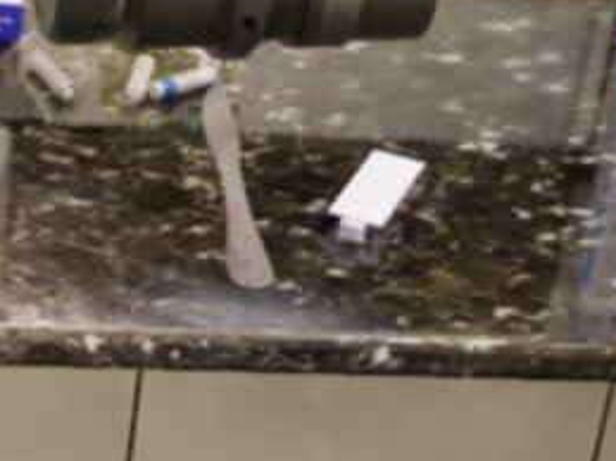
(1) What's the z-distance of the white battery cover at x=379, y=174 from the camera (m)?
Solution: 1.34 m
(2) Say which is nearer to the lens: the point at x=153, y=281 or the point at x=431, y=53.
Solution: the point at x=153, y=281
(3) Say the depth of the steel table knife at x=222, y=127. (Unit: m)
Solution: 1.37 m
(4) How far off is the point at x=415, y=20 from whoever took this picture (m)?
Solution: 0.91 m
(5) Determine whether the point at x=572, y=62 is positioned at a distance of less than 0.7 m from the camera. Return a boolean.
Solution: false
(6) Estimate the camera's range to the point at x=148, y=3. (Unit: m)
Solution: 0.87 m
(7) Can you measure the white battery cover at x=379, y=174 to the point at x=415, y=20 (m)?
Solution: 0.44 m
